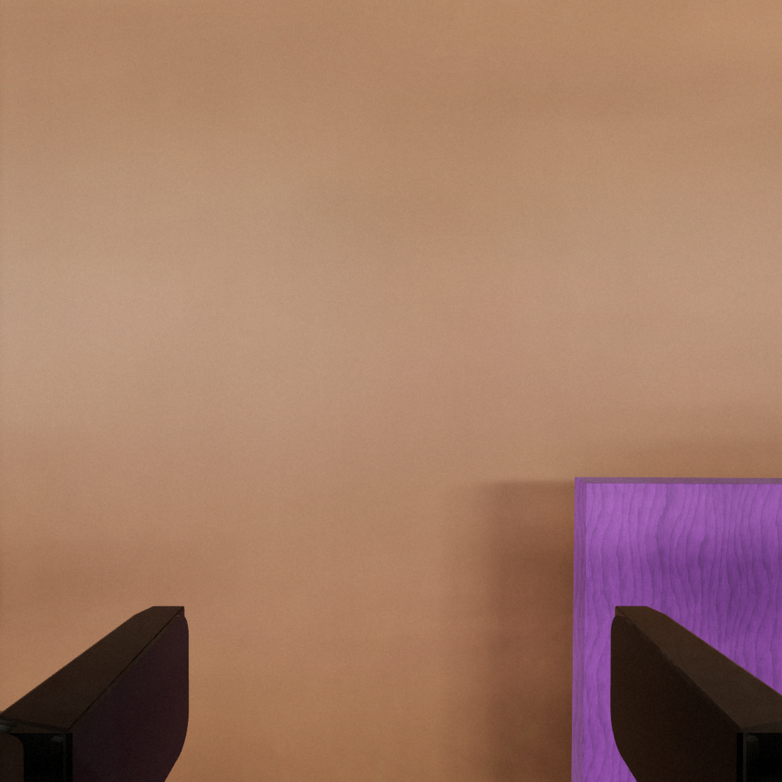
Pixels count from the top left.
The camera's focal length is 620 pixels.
> Please give the horizontal and the vertical move that line up the jaws with pixel (655, 246). Use centimeters. Round it. Return JSON. Positive means right and up.
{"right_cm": 16, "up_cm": 13}
> Pixel (654, 499) vs. pixel (237, 586) — which is nearer the gripper? Return JSON.
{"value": "pixel (654, 499)"}
> 18 cm forward along the gripper axis — would that still leave it short of pixel (655, 246)? Return JSON.
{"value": true}
